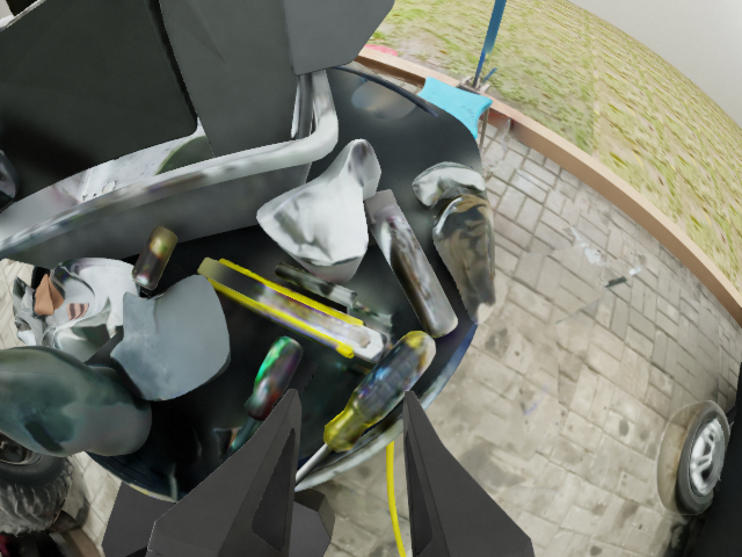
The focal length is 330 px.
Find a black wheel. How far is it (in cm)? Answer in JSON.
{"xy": [702, 429], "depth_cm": 80.4}
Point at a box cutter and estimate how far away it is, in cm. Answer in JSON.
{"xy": [332, 322], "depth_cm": 22.1}
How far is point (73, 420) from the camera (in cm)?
11.8
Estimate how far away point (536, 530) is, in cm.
82.0
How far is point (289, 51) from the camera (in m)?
0.185
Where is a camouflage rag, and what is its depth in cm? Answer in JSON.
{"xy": [473, 269], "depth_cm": 26.3}
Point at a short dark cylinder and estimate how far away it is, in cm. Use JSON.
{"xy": [160, 255], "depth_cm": 21.1}
